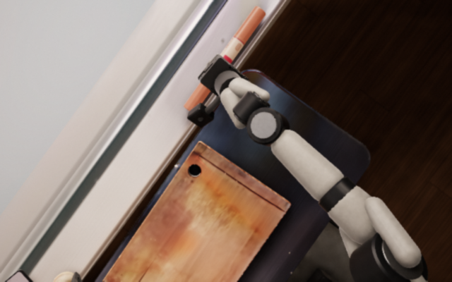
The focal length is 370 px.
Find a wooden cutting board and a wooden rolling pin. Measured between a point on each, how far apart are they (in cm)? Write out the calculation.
Wooden cutting board: at (213, 238), depth ≈ 87.2 cm
Wooden rolling pin: at (247, 25), depth ≈ 84.0 cm
Offset across the image ≈ 49.4 cm
Depth offset = 87.2 - 84.0 = 3.2 cm
Total distance = √(offset across the image² + depth offset²) = √(49.4² + 3.2²) = 49.5 cm
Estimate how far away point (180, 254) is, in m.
0.872
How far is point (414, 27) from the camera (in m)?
1.567
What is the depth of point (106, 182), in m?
0.885
